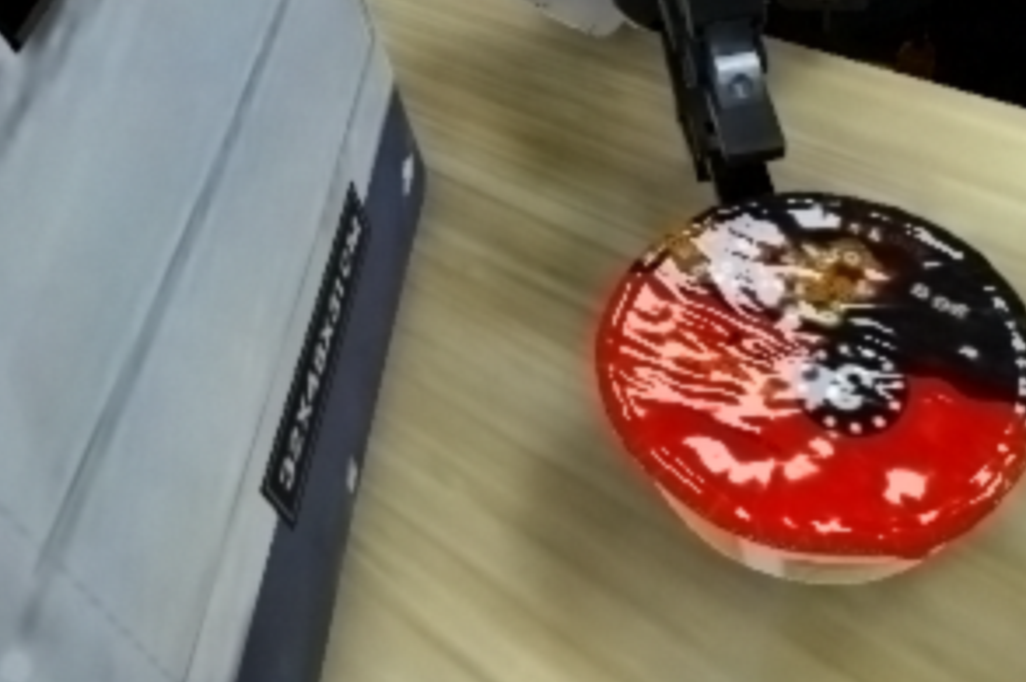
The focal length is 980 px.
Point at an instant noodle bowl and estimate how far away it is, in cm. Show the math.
Location: (863, 351)
Endpoints: (697, 215), (955, 538)
Apparent size = sqrt((955 - 697)**2 + (538 - 215)**2) = 413 px
Physical size ~ 14.0 cm
Distance = focal length * physical size / apparent size = 980 * 14.0 / 413 = 33.2 cm
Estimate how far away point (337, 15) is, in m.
0.41
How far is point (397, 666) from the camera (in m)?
0.36
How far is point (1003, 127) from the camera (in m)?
0.47
